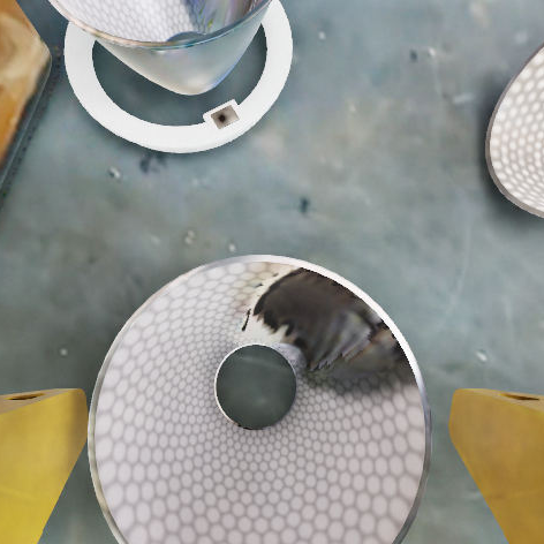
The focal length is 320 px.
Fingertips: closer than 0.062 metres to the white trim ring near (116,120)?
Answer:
nope
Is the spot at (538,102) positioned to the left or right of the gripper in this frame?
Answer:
right
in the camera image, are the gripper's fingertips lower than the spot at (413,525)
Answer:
nope
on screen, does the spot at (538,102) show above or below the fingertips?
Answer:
above
